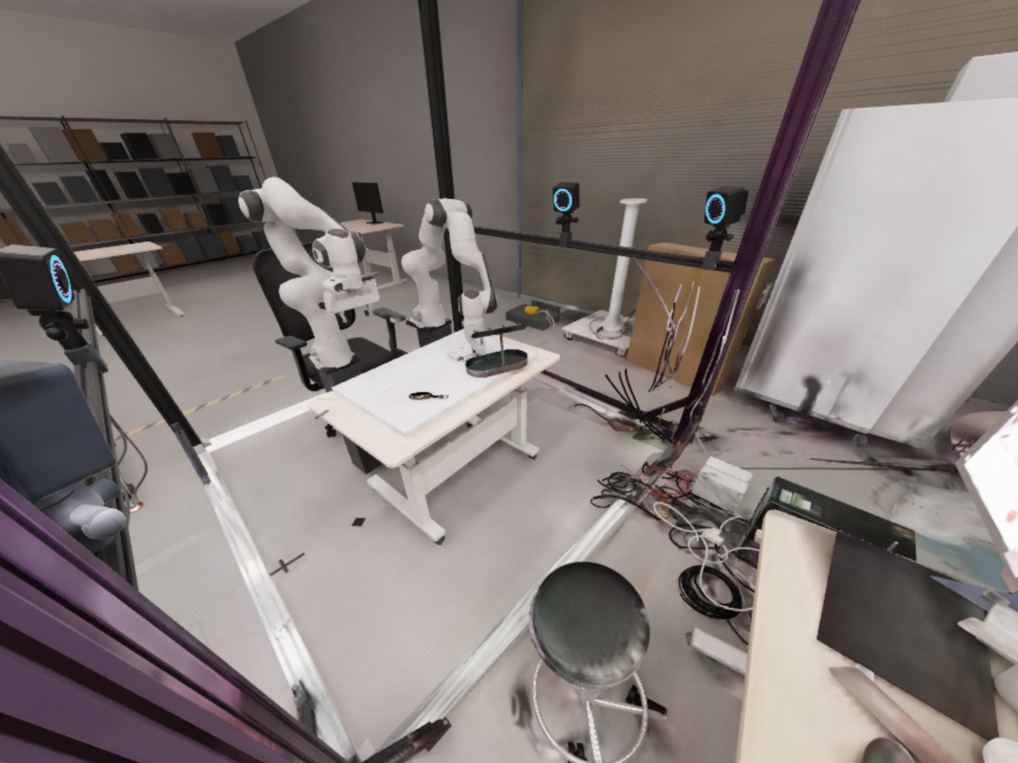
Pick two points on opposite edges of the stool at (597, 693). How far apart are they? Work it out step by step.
Physical span ≈ 34.1 cm
Edges: (533, 706), (642, 685)
Span in the image = √((642 − 533)² + (706 − 685)²) = 111 px
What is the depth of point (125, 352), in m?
1.775
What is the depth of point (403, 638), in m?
1.321
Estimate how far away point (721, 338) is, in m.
1.708
